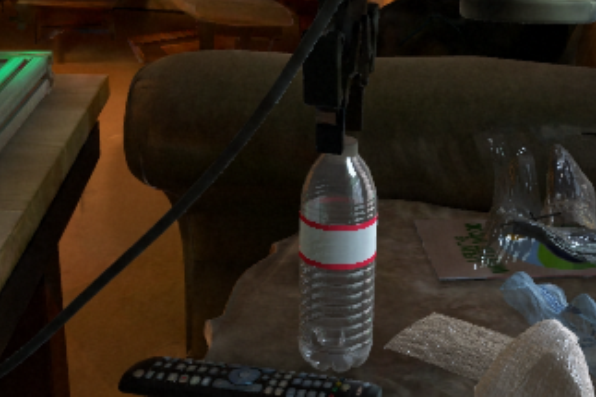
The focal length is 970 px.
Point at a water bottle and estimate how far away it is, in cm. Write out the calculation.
Location: (349, 255)
Edges: (298, 263), (374, 263)
Apparent size = 374 - 298 = 76 px
Physical size ~ 6.3 cm
Depth = focal length * physical size / apparent size = 970 * 6.3 / 76 = 80.4 cm
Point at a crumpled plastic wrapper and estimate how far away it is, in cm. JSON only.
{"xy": [550, 305], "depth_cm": 91.5}
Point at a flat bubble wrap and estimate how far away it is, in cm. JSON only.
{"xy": [447, 348], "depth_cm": 84.7}
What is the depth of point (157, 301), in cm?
212.6
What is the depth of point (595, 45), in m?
1.387
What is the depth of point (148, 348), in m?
1.929
